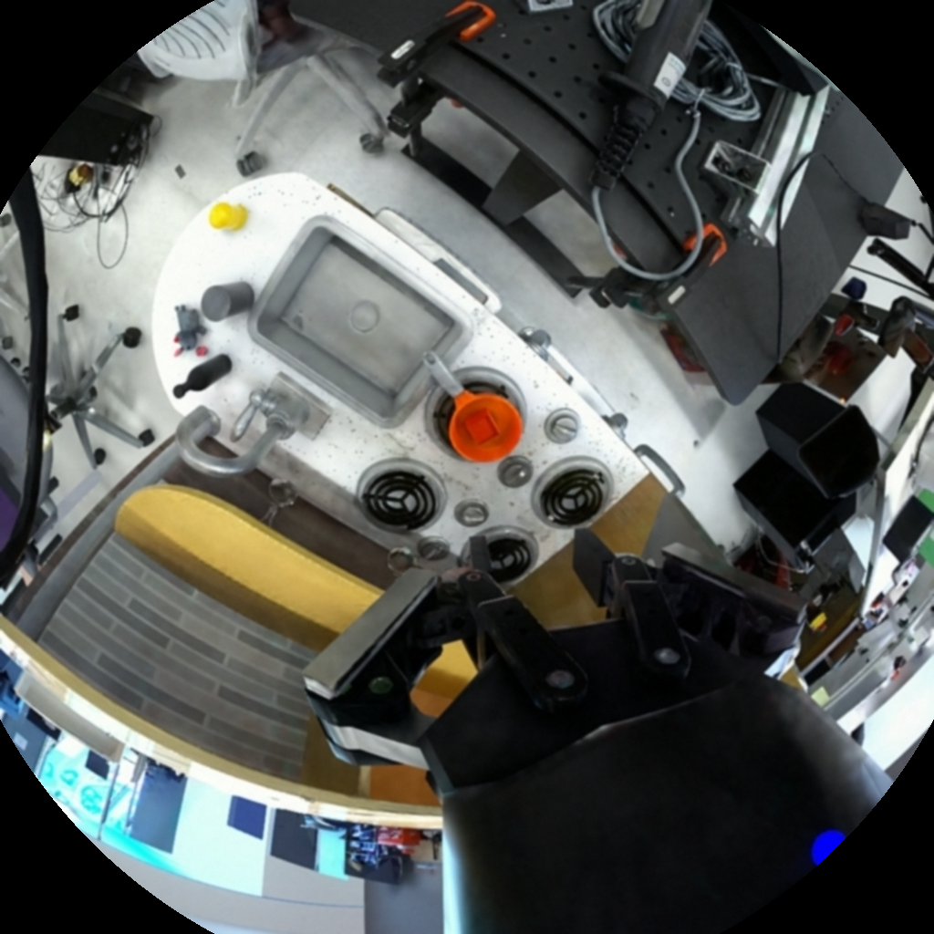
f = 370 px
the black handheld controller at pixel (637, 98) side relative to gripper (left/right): right
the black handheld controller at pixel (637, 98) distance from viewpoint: 142 millimeters
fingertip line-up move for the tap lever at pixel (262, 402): left: 271 millimeters, up: 69 millimeters
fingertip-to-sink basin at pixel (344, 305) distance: 434 millimeters
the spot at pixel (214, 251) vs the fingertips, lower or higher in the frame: higher
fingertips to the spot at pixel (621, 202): right: 96 millimeters, up: 234 millimeters, forward: 98 millimeters
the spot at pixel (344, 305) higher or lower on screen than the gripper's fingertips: higher
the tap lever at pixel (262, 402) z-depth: 392 millimeters
